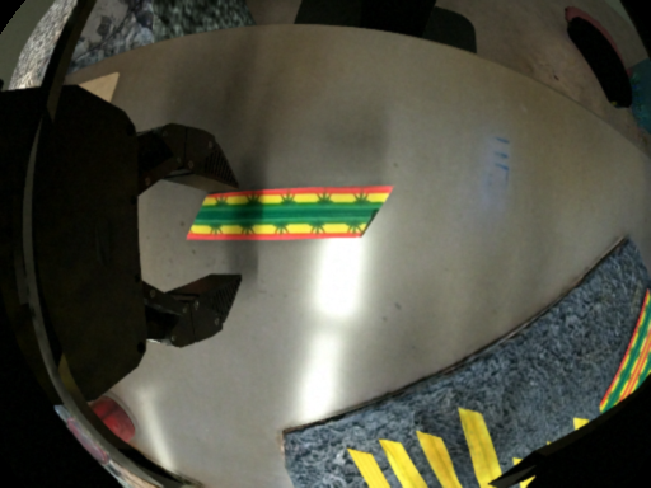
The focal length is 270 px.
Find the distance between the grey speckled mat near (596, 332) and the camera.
The depth is 0.189 metres.
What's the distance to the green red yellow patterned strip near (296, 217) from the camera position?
I'd estimate 0.239 metres.
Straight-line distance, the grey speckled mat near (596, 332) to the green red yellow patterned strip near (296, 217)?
The distance is about 0.381 metres.
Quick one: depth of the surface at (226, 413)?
I'd say 0.264 metres.
